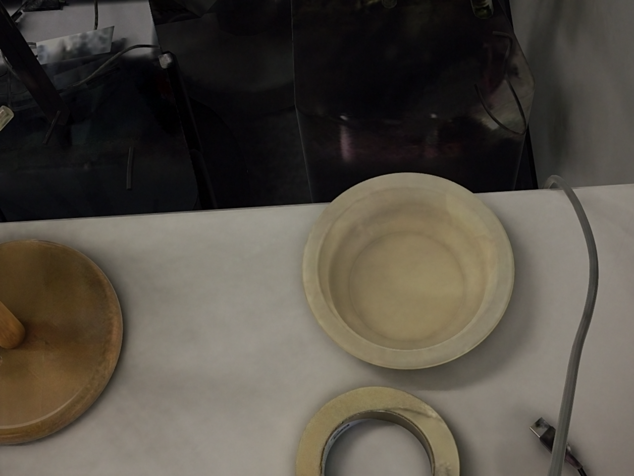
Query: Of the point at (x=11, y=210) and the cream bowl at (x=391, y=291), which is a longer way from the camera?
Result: the point at (x=11, y=210)
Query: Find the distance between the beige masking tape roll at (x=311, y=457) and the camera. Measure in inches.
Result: 30.1 inches
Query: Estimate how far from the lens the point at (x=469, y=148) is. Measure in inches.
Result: 51.8 inches
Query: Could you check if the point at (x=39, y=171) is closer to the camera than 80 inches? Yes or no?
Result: yes
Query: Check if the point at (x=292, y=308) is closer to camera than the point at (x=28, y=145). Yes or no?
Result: yes
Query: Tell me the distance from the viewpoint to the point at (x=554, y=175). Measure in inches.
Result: 32.5 inches
